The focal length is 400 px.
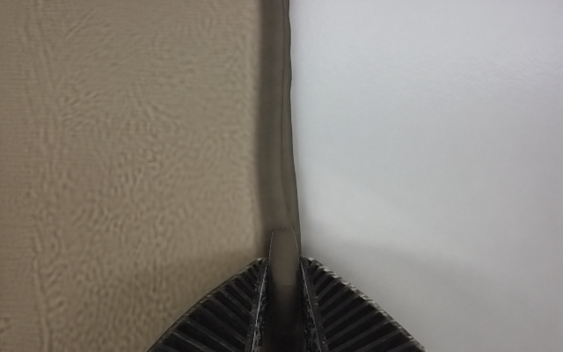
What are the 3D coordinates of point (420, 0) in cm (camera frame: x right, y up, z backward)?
(6.1, 7.7, -17.4)

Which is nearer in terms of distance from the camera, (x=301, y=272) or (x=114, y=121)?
(x=301, y=272)

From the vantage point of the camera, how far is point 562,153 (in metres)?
0.157

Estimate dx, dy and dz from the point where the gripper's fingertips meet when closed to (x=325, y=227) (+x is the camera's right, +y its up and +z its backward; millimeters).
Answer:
(15, 12, -12)

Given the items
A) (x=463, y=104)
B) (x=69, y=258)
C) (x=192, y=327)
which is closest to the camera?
(x=192, y=327)

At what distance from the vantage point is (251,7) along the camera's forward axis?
0.168m

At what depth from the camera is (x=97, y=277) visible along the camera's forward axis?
0.139m

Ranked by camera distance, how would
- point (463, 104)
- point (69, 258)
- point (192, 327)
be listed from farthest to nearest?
point (463, 104), point (69, 258), point (192, 327)

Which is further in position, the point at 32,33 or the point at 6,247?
the point at 32,33

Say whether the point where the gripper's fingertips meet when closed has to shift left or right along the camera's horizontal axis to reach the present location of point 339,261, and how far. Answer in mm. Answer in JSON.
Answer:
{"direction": "right", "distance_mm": 20}

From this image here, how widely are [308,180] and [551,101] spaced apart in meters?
0.105

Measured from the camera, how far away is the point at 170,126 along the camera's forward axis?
0.503ft

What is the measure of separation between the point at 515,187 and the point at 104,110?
16.2cm

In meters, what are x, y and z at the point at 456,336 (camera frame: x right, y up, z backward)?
(0.061, -0.056, -0.139)

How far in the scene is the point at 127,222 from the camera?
0.473ft

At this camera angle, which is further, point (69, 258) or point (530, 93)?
point (530, 93)

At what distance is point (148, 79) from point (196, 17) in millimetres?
34

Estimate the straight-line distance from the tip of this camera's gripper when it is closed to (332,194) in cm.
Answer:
3.4

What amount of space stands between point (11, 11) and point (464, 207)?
0.200 metres

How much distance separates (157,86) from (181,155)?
31mm

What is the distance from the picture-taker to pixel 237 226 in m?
0.143

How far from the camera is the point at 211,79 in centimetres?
15.9

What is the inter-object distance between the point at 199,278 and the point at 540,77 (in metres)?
0.158

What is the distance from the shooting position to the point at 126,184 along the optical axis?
0.148 m

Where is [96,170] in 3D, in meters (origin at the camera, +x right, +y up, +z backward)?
(-0.069, 0.002, -0.149)

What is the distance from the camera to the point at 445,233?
148 millimetres

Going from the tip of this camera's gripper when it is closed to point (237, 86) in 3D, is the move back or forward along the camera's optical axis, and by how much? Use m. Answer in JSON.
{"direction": "forward", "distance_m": 0.022}
